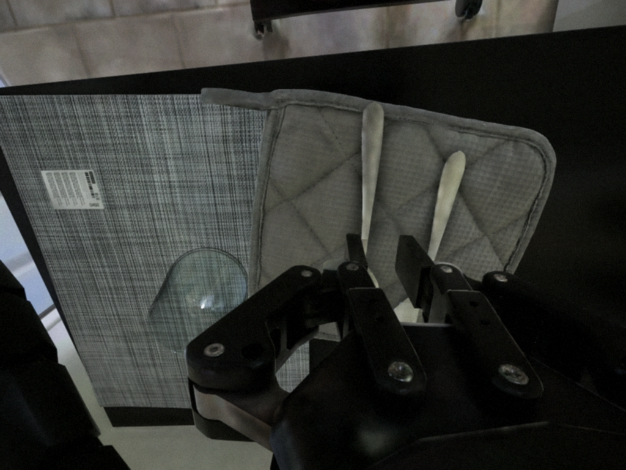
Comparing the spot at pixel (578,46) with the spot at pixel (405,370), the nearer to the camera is the spot at pixel (405,370).
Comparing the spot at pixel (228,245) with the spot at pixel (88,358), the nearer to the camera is the spot at pixel (228,245).
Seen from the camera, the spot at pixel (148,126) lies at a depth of 330mm.
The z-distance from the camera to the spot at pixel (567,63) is 296mm.
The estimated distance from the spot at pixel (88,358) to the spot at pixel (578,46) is 686mm.
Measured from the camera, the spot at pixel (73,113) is 328mm away.
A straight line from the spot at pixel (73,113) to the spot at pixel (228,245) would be 207mm long.
